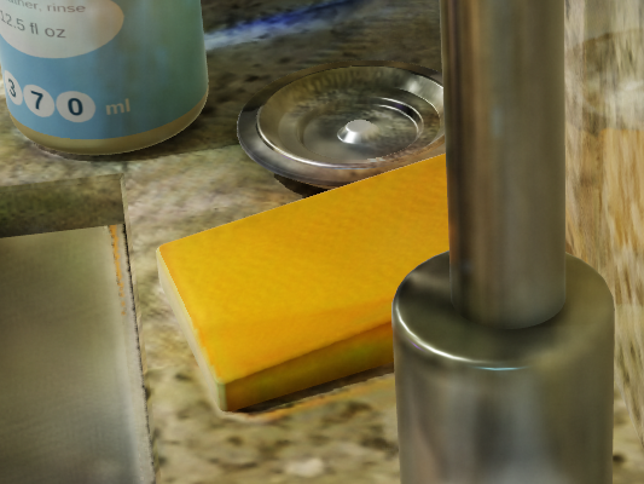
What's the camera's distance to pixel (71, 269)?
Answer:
About 0.733 m
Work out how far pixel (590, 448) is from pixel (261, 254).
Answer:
About 0.212 m
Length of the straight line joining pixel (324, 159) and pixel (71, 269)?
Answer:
About 0.097 m
